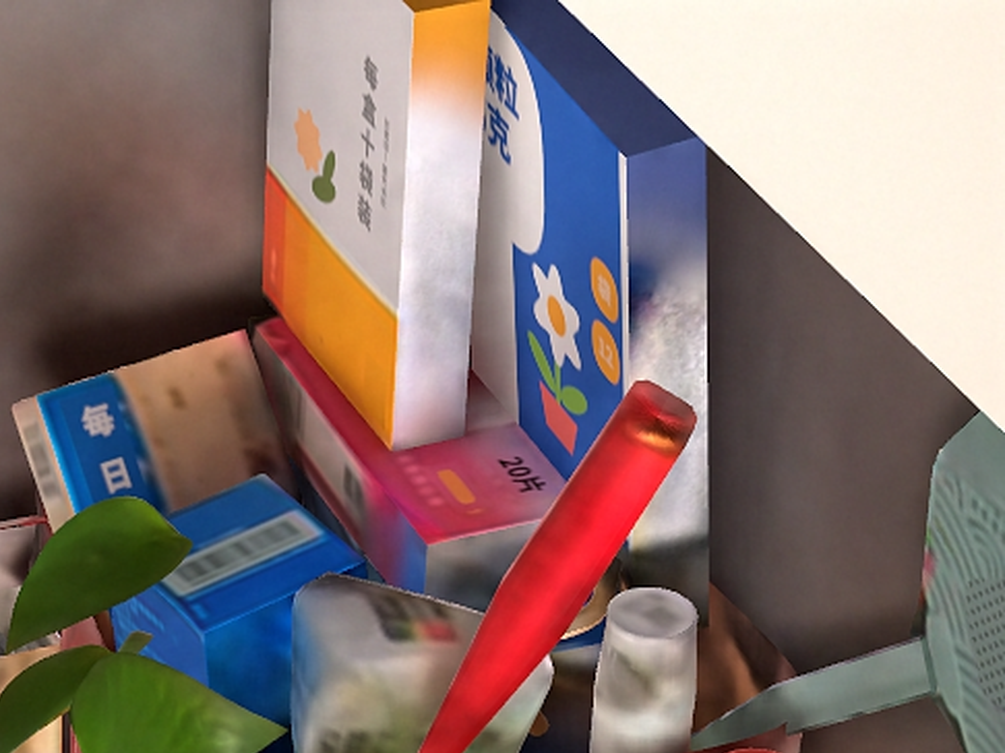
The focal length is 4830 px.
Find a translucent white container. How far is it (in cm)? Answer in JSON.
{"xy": [660, 677], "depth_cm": 134.0}
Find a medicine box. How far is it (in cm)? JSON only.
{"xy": [418, 102], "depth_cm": 134.3}
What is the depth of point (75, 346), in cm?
146.3
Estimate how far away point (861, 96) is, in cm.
57.1
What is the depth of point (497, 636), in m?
1.268
